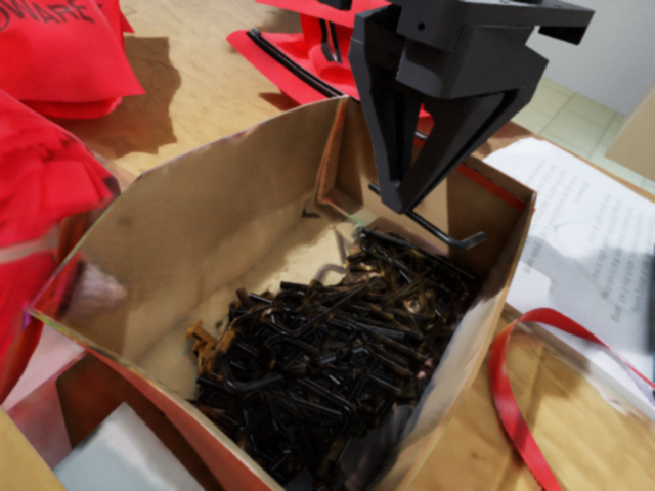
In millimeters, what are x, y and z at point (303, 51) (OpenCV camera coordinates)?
(-21, -168, 377)

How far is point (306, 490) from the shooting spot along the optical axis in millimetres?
155

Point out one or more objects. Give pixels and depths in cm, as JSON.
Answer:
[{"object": "red strap ribbons", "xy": [530, 459], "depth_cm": 20.0}, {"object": "thin metal rod", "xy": [405, 243], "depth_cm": 26.7}]

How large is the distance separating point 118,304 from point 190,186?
60 millimetres

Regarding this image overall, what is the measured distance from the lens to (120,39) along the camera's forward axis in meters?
0.304

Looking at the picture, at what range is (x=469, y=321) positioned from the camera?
0.213 m

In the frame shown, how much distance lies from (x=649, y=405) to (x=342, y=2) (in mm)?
252

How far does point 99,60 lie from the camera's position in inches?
10.86

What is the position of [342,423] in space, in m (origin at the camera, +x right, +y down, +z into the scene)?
(0.006, 0.070, 0.171)

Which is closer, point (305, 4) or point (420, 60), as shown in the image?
point (420, 60)

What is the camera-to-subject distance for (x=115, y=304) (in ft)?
0.580

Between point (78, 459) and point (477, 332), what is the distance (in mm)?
147

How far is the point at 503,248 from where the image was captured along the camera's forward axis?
254 millimetres

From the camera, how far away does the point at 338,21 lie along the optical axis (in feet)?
1.111

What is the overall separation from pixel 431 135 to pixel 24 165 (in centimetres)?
15.6

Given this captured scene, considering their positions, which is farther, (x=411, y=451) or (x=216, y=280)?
(x=216, y=280)

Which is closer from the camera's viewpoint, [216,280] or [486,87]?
[486,87]

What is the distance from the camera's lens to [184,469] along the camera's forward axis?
12.9cm
